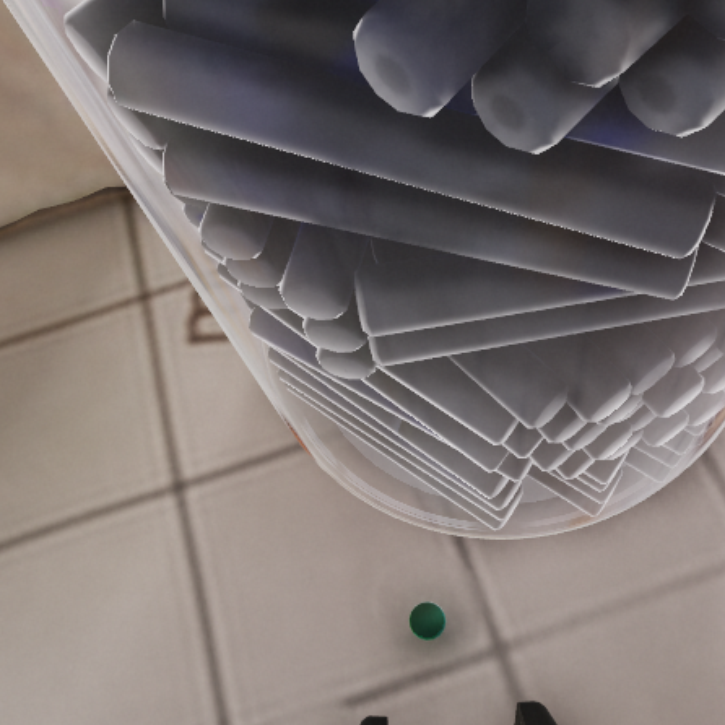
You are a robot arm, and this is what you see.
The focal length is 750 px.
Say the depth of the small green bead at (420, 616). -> 12.9 cm
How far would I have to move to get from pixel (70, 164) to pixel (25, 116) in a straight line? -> 1.6 cm
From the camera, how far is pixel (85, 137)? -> 17.2 cm
